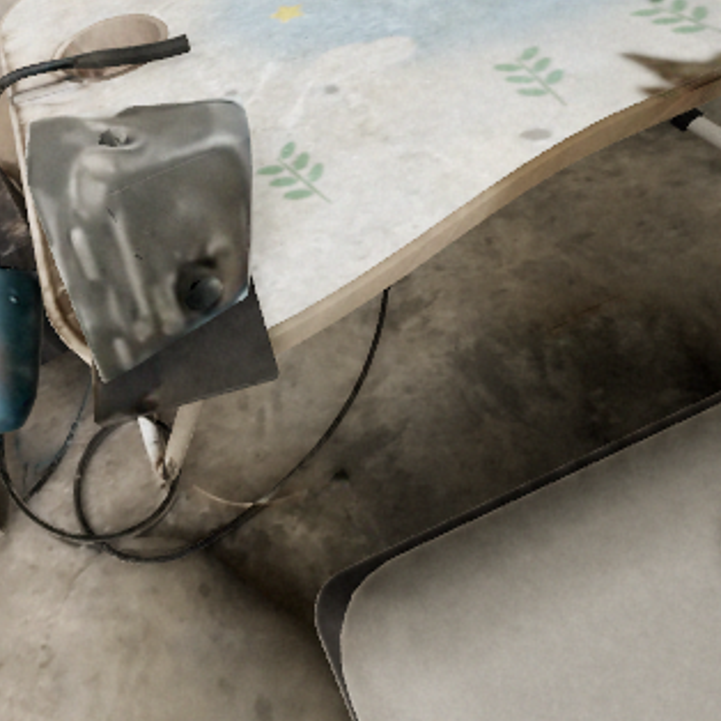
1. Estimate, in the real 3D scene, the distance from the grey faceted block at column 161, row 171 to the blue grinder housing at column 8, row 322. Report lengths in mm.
Approximately 255 mm.
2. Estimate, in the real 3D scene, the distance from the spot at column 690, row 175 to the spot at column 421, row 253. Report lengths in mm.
Approximately 508 mm.
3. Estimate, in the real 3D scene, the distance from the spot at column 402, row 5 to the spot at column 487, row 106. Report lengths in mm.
Approximately 105 mm.
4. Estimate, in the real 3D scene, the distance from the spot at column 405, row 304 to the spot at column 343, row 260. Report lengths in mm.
Approximately 294 mm.
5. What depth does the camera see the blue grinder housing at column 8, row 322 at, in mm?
Approximately 254 mm.
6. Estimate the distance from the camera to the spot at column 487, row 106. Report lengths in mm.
Approximately 221 mm.
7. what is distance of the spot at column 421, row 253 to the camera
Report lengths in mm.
Approximately 185 mm.
